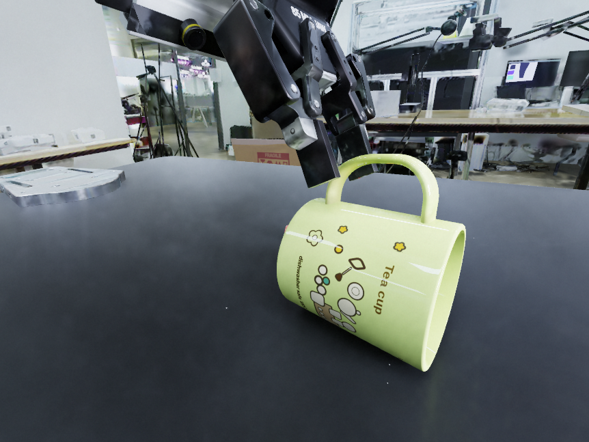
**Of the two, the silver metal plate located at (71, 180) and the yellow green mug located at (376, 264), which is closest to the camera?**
the yellow green mug

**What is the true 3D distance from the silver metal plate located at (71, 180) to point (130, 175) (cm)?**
12.5 cm

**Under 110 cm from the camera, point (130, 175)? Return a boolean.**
true

